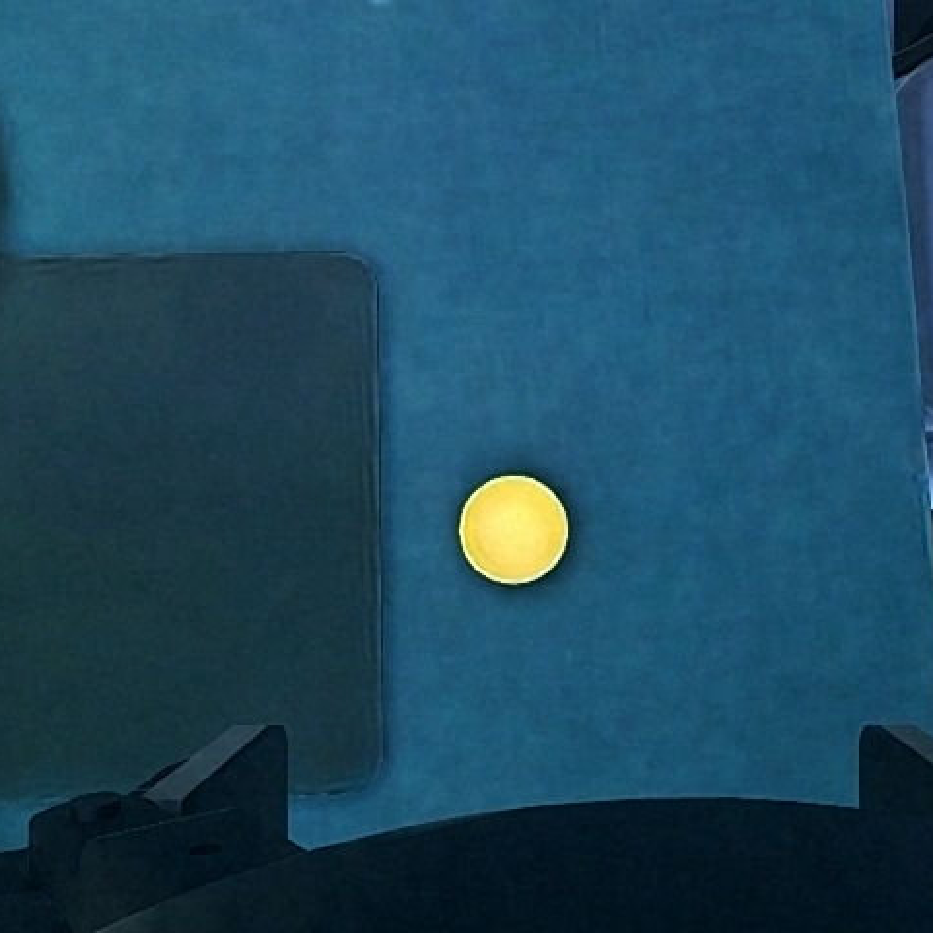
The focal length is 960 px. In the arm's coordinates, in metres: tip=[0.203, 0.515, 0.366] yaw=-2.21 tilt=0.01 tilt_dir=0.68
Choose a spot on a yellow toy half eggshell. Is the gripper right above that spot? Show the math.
Yellow toy half eggshell: pixel (527, 545)
Going straight down, the gripper lands at: (563, 587)
Error right in the picture: about -0.016 m
Error up in the picture: about 0.020 m
Picture right, in the arm's axes = (cos(yaw), sin(yaw)) = (cos(-2.21), sin(-2.21)) = (-0.597, -0.803)
Picture up, in the arm's axes = (-sin(yaw), cos(yaw)) = (0.803, -0.597)
Move = error right * picture right + error up * picture up = -0.016 * (-0.597, -0.803) + 0.020 * (0.803, -0.597) = (0.026, 0.001) m
Goal = tip + move = (0.203, 0.515) + (0.026, 0.001) = (0.229, 0.516) m
Length of the move = sqrt(0.026^2 + 0.001^2) = 0.026 m
Lined up (within 0.02 m)? 0.026 >= 0.02, so no
